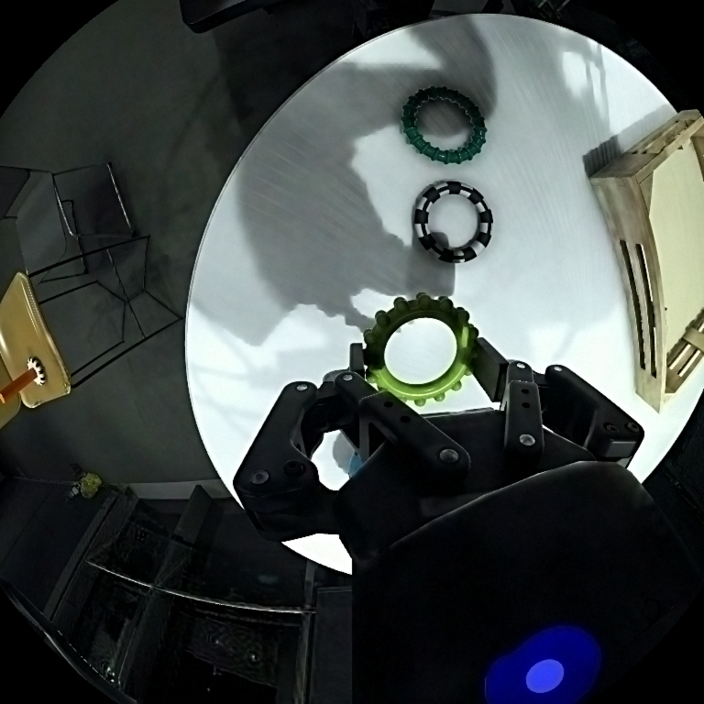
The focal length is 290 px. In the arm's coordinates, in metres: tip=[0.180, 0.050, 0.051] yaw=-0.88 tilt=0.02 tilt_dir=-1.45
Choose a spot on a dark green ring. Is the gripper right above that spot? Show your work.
Dark green ring: at (426, 95)
Spot straight below the gripper: (401, 317)
Error right in the image ≈ 0.023 m
Error up in the image ≈ 0.168 m
Image right, in the arm's axes = (cos(yaw), sin(yaw)) = (cos(-0.88), sin(-0.88)) = (0.637, -0.771)
Image up, in the arm's axes = (-sin(yaw), cos(yaw)) = (0.771, 0.637)
Move = error right × image right + error up × image up = 0.023 × (0.637, -0.771) + 0.168 × (0.771, 0.637) = (0.144, 0.089) m
Target = tip + move = (0.180, 0.050) + (0.144, 0.089) = (0.324, 0.139) m
Length of the move = √(0.144² + 0.089²) = 0.169 m
Lined up (within 0.02 m)? 0.169 ≥ 0.02, so no
